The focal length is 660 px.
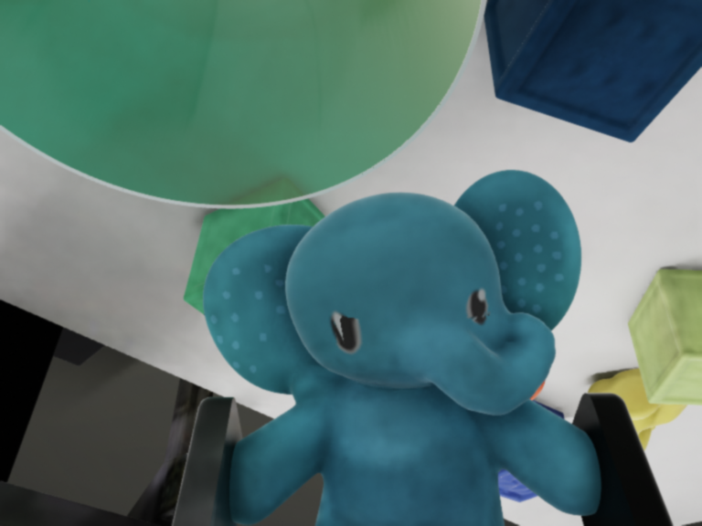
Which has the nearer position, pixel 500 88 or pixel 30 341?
pixel 500 88

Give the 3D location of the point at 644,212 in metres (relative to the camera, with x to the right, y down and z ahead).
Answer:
(0.147, -0.025, 0.332)

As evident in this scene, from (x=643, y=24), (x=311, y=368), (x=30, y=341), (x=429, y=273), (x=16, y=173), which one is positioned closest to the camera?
(x=429, y=273)

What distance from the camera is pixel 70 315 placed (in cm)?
42.5

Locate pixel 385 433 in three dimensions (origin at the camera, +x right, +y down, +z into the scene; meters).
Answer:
(0.006, 0.031, 0.122)

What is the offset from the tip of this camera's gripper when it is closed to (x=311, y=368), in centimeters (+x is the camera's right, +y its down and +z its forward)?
(-1.9, -0.6, 0.1)

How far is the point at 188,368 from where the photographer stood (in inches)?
18.60

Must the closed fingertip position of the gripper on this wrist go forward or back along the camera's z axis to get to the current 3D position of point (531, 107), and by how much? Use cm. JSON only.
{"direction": "forward", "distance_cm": 8.5}

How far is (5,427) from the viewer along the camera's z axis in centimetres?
52.2

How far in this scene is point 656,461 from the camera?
1.855ft

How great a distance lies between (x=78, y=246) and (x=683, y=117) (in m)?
0.31

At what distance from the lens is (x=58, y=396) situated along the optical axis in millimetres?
1857

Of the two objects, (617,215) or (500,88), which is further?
(617,215)

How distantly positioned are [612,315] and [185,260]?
0.26m

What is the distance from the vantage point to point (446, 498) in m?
0.12

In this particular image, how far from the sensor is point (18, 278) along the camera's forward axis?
396mm

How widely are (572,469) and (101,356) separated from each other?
5.606 feet

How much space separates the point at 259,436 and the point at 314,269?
3.4 cm

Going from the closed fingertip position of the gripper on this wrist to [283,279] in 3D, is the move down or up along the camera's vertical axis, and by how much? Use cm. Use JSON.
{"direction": "up", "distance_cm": 2.4}

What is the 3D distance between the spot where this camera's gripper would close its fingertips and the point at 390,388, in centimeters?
0.9

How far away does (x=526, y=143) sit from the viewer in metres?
0.30

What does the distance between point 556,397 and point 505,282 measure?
0.38 meters

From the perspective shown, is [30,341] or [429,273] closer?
[429,273]

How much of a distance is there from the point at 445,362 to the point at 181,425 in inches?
18.31

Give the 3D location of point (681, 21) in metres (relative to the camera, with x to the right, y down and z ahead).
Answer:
(0.097, -0.071, 0.195)

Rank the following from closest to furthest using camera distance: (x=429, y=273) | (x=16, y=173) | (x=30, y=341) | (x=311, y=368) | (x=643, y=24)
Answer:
(x=429, y=273), (x=311, y=368), (x=643, y=24), (x=16, y=173), (x=30, y=341)

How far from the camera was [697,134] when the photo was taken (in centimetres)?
29.3
